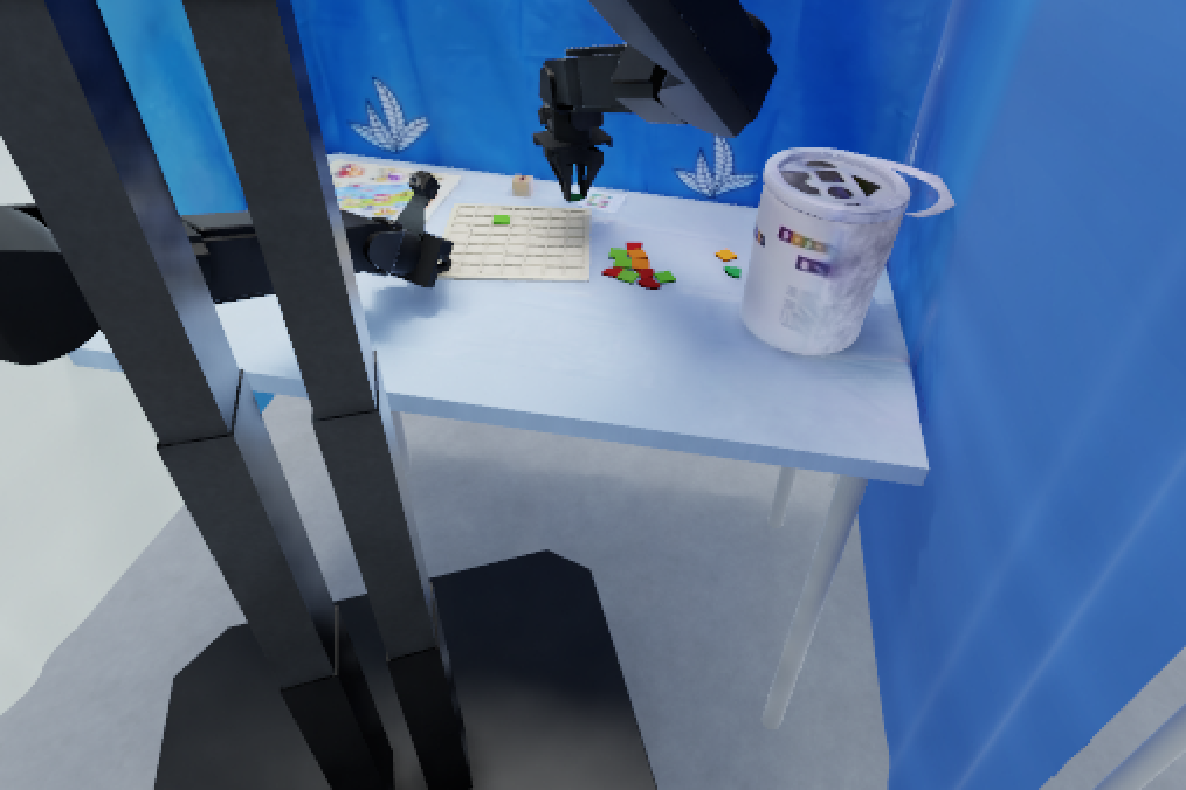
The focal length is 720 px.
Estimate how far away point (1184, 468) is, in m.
0.41
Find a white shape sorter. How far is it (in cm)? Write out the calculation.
Pixel: (897, 195)
Edges: (765, 170), (950, 207)
Apparent span = √((950 − 765)² + (207 − 170)²) = 189 px
Real span ≈ 22.6 cm
Depth = focal length × real span ÷ apparent span = 720 × 22.6 ÷ 189 = 86.1 cm
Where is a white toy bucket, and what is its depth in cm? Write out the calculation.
Pixel: (803, 312)
Edges: (748, 262), (874, 290)
Apparent span = √((874 − 748)² + (290 − 262)²) = 129 px
Real span ≈ 16.3 cm
Depth = focal length × real span ÷ apparent span = 720 × 16.3 ÷ 129 = 91.0 cm
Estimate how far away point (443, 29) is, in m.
1.12
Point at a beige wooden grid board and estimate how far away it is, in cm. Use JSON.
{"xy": [546, 232], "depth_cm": 111.7}
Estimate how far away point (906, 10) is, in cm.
107.0
